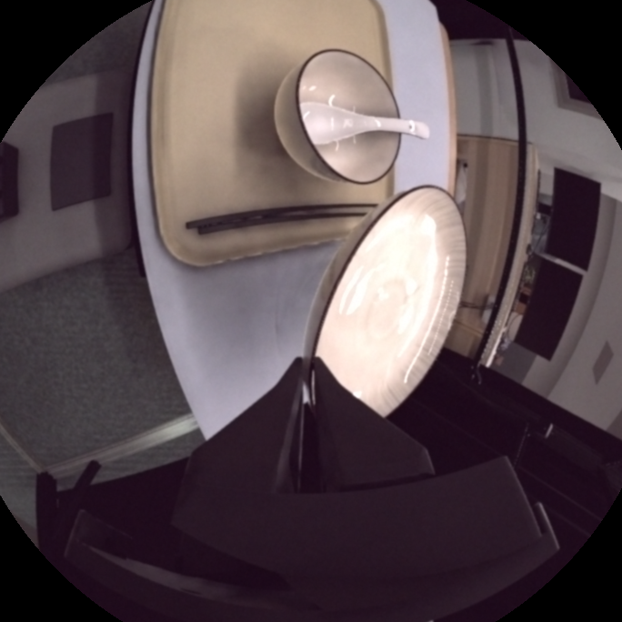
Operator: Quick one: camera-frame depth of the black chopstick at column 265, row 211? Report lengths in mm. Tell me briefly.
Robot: Approximately 193 mm.
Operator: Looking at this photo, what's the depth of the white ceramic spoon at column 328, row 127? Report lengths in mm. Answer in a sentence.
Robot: That's 175 mm.
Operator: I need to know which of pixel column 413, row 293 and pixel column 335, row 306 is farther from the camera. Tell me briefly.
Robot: pixel column 413, row 293
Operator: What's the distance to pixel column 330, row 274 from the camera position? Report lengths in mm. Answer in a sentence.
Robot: I'd estimate 98 mm.
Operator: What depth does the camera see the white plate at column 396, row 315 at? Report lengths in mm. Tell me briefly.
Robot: 182 mm.
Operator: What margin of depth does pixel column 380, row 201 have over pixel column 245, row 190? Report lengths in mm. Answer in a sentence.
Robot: That's about 104 mm.
